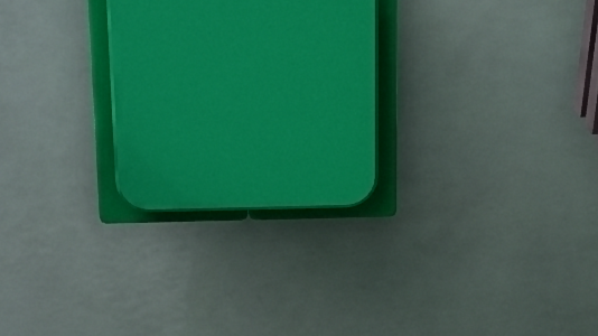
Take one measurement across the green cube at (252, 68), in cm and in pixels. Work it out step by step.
Actual size ≈ 3.2 cm
Edge pixels: (92, 72), (397, 66)
Size in the image = √((397 - 92)² + (72 - 66)²) = 305 px
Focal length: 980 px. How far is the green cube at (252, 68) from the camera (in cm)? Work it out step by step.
Distance from the camera = focal length × actual size / size in the image = 980 × 3.2 / 305 = 10.3 cm
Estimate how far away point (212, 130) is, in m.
0.098
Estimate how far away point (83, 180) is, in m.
0.143
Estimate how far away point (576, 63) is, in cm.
14.1
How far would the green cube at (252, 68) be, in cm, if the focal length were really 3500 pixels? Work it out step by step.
Distance from the camera = focal length × actual size / size in the image = 3500 × 3.2 / 305 = 36.7 cm
